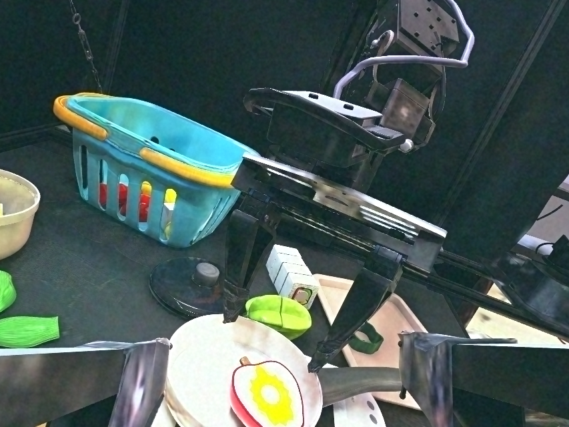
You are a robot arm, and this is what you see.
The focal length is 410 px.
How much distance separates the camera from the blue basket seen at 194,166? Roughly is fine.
The camera is separated from the blue basket seen at 194,166 by 0.45 m.
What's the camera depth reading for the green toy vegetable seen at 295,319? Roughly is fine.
The camera is separated from the green toy vegetable seen at 295,319 by 0.43 m.
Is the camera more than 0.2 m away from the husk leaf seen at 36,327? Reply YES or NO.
YES
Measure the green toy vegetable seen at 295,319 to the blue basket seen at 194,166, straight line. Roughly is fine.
As the crow flies, the green toy vegetable seen at 295,319 to the blue basket seen at 194,166 is 0.20 m.
